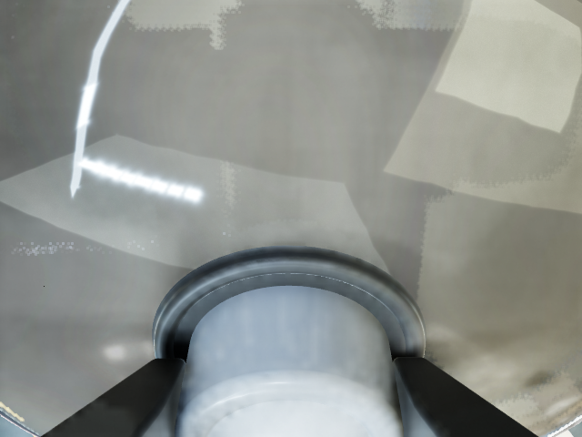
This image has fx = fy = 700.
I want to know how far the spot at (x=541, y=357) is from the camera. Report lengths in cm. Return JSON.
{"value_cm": 9.6}
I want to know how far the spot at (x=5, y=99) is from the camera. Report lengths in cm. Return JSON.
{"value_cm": 7.2}
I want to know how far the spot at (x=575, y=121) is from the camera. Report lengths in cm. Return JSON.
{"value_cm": 7.3}
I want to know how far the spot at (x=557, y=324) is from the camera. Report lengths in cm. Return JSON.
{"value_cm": 9.1}
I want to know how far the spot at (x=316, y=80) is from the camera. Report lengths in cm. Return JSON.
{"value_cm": 6.9}
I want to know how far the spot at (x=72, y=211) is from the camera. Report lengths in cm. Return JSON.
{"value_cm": 7.9}
